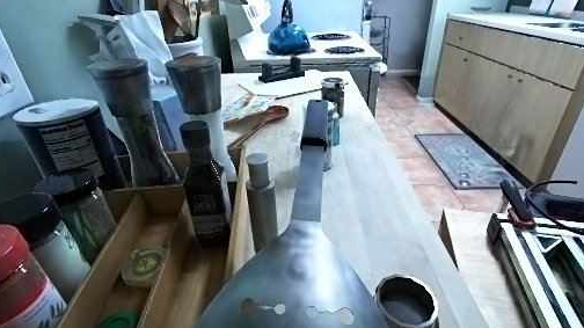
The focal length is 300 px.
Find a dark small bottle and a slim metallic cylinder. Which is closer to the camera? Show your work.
Dark small bottle: pixel (217, 223), depth ≈ 33.4 cm
Slim metallic cylinder: pixel (260, 197), depth ≈ 25.0 cm
Depths: 25.0 < 33.4
Answer: slim metallic cylinder
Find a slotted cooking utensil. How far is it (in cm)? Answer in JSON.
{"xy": [305, 272], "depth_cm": 8.4}
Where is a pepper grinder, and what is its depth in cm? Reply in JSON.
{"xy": [140, 153], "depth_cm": 39.6}
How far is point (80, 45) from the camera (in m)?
0.51
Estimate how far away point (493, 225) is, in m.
0.49
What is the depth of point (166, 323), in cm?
27.5
